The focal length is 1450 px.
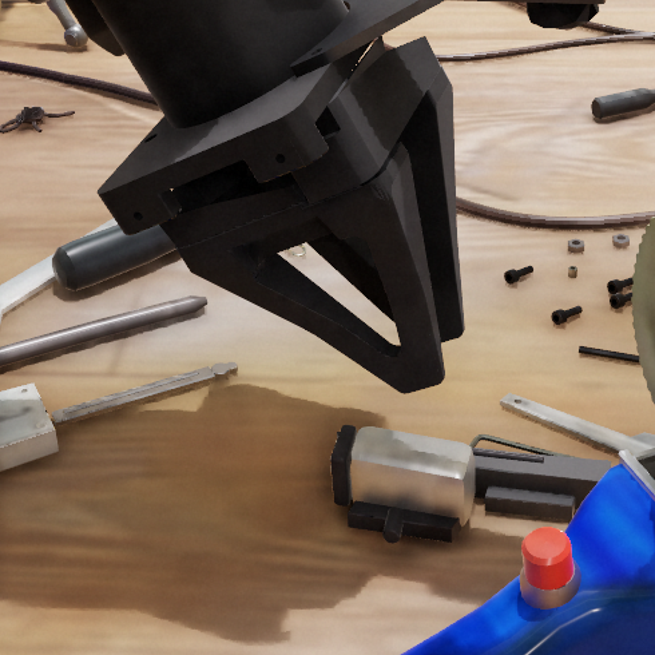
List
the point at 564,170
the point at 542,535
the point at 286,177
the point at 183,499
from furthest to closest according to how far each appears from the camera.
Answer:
the point at 564,170 > the point at 183,499 > the point at 286,177 > the point at 542,535

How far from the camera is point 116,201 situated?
0.365 m

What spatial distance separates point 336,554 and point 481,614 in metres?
0.099

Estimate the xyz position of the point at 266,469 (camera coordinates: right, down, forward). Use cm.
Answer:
(-1.9, 4.5, 45.9)

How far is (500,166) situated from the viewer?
0.622 meters

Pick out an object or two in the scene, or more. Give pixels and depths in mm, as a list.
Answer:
- silver metal bar (614, 441): 459 mm
- open end wrench (19, 286): 549 mm

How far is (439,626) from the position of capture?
1.313ft

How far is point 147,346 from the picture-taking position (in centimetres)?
51.9

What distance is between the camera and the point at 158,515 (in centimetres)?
44.3

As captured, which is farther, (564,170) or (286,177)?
(564,170)

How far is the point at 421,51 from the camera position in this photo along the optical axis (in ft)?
1.315

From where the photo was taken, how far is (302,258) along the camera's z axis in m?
0.565

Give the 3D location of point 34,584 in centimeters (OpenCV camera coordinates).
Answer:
(-8.5, 7.4, 42.0)

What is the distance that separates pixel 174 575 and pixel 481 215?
226 mm

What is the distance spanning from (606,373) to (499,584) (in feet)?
0.361

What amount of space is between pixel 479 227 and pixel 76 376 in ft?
0.574

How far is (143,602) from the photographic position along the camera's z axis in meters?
0.413

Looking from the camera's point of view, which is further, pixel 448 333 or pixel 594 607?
pixel 448 333
